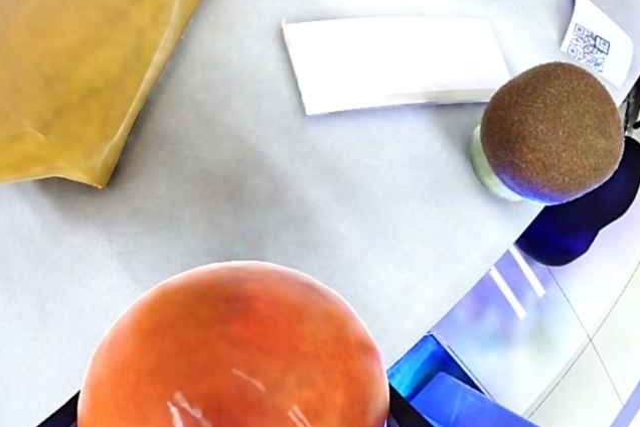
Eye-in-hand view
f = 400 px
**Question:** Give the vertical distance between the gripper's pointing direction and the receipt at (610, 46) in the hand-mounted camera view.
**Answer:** Up by 12.3cm.

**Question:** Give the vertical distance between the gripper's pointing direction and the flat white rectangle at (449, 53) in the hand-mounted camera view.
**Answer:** Up by 8.9cm.

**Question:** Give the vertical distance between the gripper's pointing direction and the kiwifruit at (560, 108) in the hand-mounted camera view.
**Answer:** Up by 7.4cm.

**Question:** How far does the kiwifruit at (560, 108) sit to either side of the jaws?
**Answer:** Right by 11.8cm.

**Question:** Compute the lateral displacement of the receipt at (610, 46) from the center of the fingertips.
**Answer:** Right by 24.1cm.

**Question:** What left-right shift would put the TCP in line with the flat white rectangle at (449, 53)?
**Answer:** Right by 10.6cm.

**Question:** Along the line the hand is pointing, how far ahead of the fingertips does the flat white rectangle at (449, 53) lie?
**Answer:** 13.6cm.

